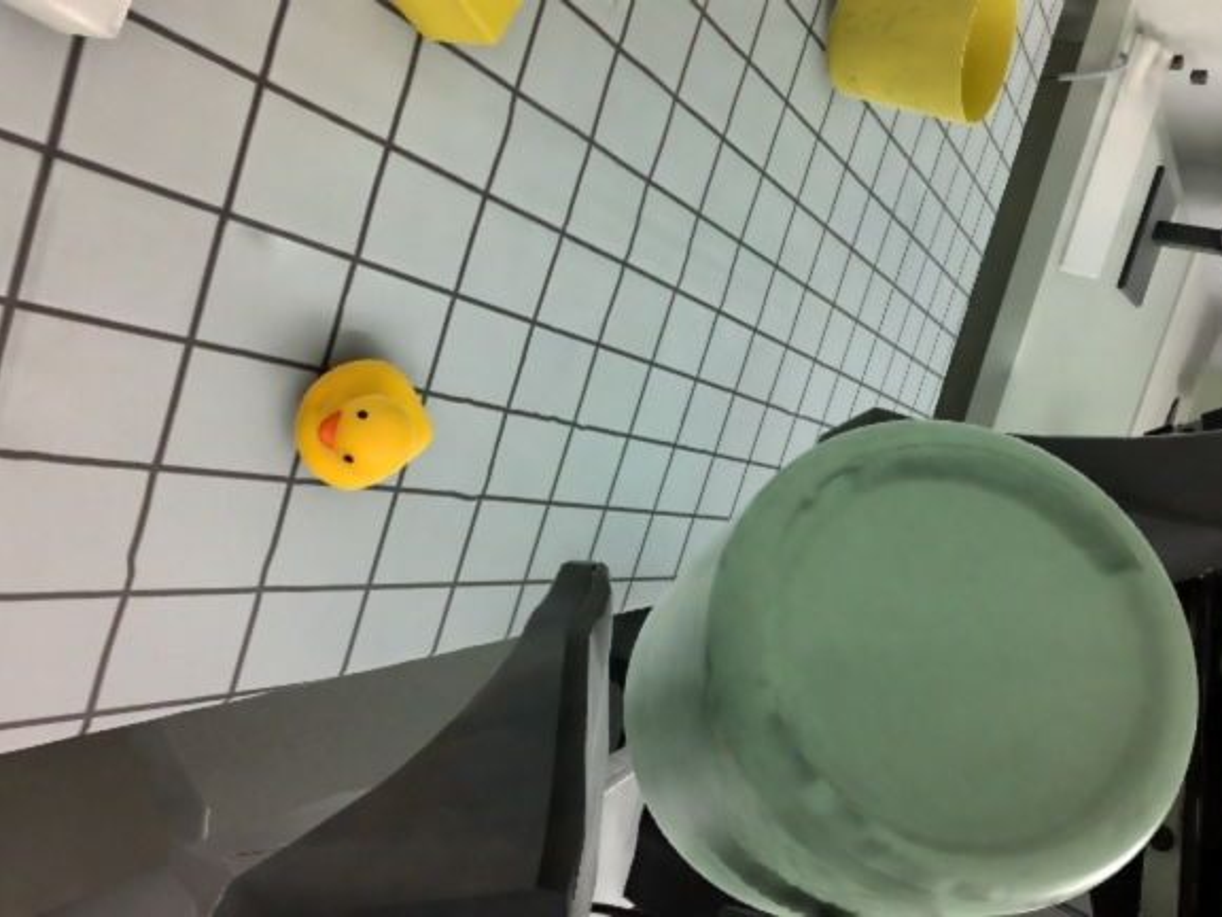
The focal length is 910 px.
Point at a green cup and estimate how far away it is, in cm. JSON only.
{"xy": [955, 578], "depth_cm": 10.6}
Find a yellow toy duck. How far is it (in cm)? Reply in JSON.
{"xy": [361, 448], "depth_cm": 28.1}
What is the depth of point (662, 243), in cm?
43.5
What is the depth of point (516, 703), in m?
0.080
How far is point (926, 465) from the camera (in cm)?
11.0
